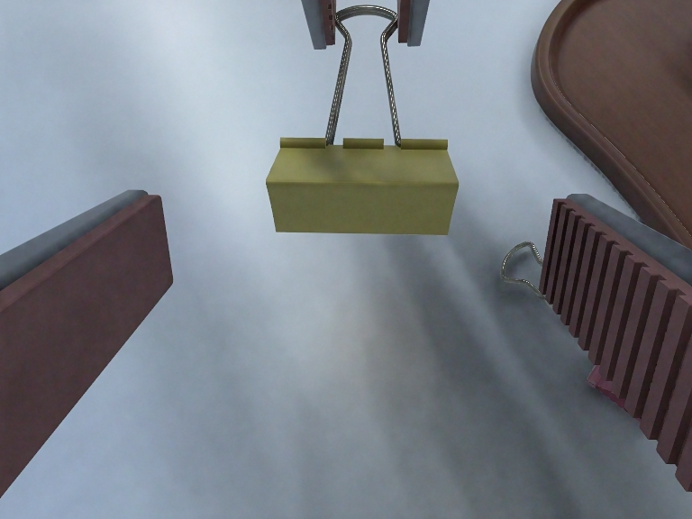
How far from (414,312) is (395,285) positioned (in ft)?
0.047

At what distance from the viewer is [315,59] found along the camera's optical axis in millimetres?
264

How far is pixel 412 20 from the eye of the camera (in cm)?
15.5

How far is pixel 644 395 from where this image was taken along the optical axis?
6.5cm

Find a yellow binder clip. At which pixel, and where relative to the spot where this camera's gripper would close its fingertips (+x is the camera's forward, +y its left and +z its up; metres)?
(314,173), offset (0.024, 0.011, 0.015)

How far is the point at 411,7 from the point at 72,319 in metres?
0.131

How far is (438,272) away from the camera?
0.723 ft

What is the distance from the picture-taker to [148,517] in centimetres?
19.3

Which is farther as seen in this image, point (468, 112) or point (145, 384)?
point (468, 112)

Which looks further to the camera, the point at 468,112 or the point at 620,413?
the point at 468,112

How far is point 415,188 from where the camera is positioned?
130mm

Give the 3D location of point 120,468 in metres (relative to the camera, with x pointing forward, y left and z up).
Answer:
(0.199, 0.090, -0.083)

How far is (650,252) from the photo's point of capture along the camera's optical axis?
6.9 centimetres

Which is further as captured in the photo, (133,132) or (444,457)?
(133,132)

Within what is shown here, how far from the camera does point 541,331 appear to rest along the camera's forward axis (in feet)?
0.687

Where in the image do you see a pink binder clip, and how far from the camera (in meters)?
(532, 286), 0.210 meters

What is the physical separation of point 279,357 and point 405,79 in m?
0.152

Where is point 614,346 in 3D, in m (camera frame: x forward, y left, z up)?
(0.072, -0.039, -0.013)

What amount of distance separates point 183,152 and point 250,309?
0.293ft
